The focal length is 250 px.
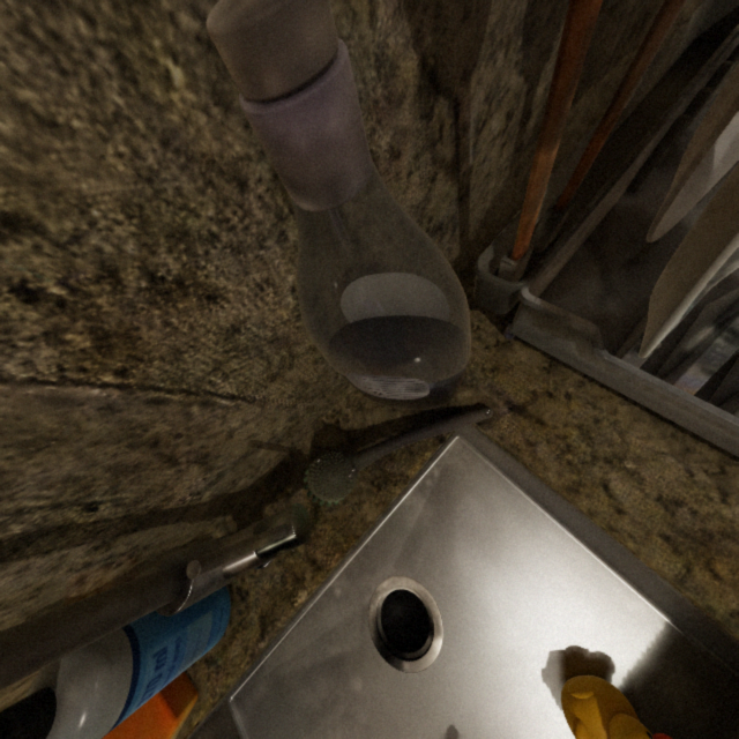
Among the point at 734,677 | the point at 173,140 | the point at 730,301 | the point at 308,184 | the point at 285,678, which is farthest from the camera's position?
the point at 285,678

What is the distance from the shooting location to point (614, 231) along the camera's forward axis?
0.939 feet

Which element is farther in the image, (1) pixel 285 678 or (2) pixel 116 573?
(1) pixel 285 678

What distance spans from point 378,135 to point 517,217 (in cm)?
17.0

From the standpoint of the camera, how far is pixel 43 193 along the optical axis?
77 millimetres

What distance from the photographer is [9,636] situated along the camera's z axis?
0.374 feet

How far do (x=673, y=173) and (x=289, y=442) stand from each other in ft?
1.80

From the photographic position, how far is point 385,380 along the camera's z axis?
0.18m

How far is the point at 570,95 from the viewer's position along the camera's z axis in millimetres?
119

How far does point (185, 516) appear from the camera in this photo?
0.24m

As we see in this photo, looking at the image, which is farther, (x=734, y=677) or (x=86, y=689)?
(x=734, y=677)

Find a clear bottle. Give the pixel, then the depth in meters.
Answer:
(364,290), 0.102 meters

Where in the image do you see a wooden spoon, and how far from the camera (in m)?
(559, 102), 0.117 m

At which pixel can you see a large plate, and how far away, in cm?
(669,306), 12.9 cm

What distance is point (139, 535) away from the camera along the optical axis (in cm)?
20.9

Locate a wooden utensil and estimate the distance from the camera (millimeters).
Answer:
[658,30], 129 millimeters

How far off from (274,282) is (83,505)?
0.593 feet

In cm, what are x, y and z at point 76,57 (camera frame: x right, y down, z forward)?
(-8.0, -8.5, 6.8)

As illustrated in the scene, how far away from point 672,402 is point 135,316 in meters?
0.36

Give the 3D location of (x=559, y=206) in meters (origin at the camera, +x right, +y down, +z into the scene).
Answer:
(0.172, -0.148, 0.227)

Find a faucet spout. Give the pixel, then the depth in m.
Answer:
(103, 609), 0.143 m

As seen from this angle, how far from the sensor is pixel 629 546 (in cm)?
21.0
